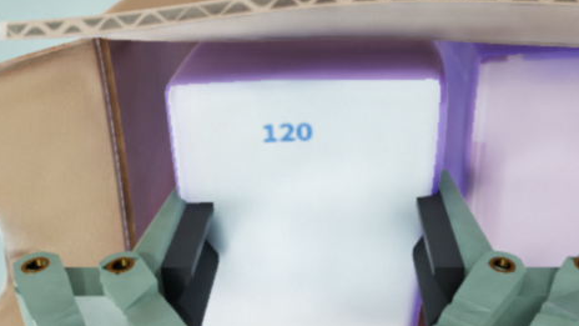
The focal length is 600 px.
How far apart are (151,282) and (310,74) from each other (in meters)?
0.067

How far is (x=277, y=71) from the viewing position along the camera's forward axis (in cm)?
16.1

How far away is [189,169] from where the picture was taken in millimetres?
170

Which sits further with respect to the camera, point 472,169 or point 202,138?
point 472,169

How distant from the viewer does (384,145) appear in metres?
0.167

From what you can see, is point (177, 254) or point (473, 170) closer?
point (177, 254)

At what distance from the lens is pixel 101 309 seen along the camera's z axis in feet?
0.457

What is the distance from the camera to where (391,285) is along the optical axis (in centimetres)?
18.9

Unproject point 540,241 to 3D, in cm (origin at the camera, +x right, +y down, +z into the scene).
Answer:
(8.6, 2.7, 19.9)

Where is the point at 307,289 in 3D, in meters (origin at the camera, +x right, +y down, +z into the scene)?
(0.006, 0.040, 0.191)

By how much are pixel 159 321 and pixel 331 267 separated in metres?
0.075

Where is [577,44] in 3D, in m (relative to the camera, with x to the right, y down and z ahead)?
(0.082, -0.034, 0.164)

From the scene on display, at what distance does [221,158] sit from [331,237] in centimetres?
4.2

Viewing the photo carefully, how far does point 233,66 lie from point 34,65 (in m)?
0.052

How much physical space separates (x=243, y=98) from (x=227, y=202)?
33mm

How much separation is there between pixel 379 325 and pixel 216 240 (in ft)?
0.204

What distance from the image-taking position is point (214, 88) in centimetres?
16.0

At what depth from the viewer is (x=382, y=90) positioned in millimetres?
159

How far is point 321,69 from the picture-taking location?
16.1 centimetres

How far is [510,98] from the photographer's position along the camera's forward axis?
178 millimetres
